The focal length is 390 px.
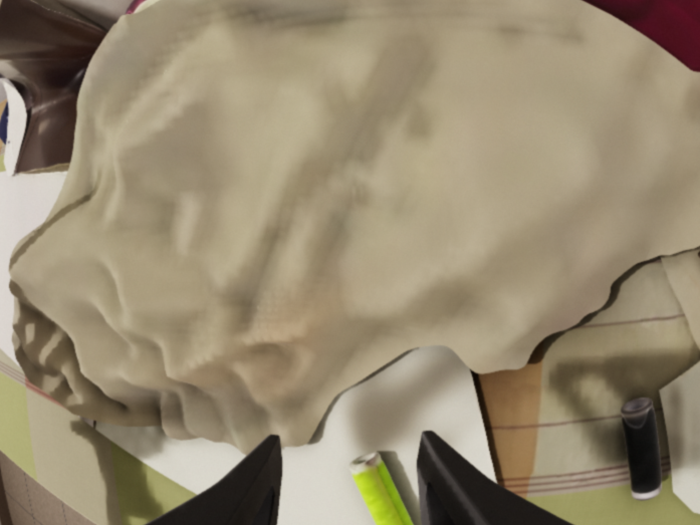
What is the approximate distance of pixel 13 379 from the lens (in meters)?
0.348

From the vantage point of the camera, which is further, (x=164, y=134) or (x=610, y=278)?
(x=164, y=134)

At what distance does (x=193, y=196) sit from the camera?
26.9 centimetres

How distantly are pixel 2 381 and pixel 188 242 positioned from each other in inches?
15.86

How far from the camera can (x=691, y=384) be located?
174 mm

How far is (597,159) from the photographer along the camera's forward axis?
0.164m

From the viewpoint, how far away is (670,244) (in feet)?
0.587

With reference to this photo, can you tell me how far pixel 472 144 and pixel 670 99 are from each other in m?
0.158

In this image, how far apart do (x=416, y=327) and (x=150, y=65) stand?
0.997 feet

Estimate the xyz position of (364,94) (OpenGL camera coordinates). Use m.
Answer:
(0.008, 0.097, -0.211)

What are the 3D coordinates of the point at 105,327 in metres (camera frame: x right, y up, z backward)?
(-0.200, -0.054, -0.273)

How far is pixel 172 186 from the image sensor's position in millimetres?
263

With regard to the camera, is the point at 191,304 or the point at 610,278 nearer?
the point at 610,278

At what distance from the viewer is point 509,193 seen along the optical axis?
0.552ft

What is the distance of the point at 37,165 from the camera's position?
35.5 centimetres

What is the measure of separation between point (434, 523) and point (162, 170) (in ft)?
0.881

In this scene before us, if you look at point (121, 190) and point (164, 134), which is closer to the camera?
point (164, 134)
